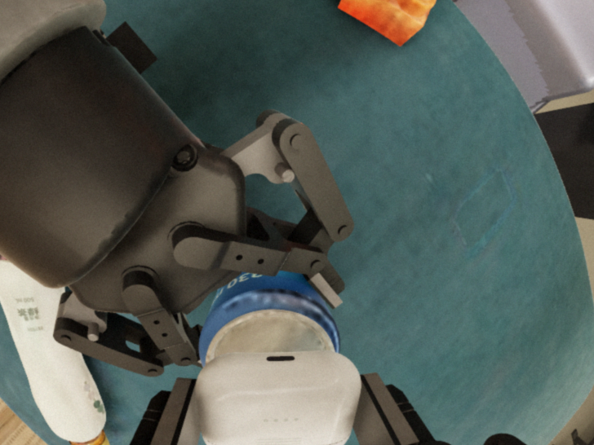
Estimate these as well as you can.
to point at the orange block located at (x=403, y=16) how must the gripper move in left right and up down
right: 9.8 cm; up: 19.3 cm
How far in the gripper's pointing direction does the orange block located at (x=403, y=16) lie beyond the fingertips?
10.2 cm
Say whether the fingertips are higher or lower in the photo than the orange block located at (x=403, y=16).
lower
